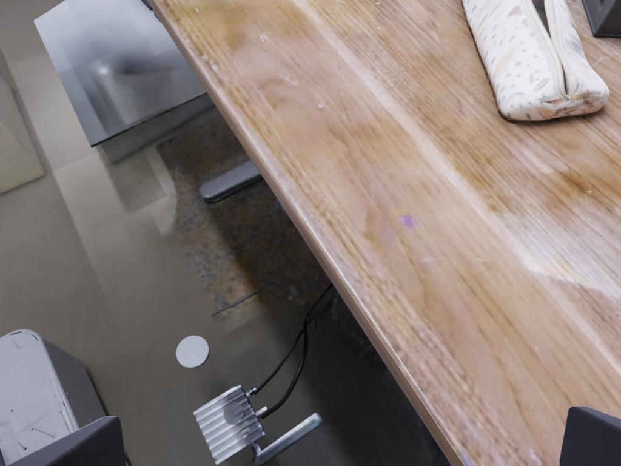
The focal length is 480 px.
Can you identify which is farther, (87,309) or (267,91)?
(87,309)

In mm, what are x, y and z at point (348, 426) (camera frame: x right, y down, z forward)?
(85, 434, 1074)

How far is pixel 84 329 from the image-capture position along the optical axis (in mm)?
1181

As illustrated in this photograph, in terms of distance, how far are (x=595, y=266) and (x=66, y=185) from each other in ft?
4.61

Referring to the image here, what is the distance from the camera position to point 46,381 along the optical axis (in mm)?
878

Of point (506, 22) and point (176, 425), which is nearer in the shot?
point (506, 22)

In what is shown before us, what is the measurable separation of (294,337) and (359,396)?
0.21m

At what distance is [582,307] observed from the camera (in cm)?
29.6

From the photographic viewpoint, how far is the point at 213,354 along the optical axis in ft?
3.78

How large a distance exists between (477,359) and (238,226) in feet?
3.56

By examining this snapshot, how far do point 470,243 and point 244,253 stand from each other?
1.00m

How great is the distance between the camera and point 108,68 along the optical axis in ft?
3.92

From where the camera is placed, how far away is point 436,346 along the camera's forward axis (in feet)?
0.94

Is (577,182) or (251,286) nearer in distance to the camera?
(577,182)

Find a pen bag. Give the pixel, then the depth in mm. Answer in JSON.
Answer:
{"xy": [512, 46], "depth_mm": 368}

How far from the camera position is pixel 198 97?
3.790 feet

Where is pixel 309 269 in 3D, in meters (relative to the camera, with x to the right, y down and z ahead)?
(-0.002, 0.095, 1.260)

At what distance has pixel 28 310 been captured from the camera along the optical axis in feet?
3.95
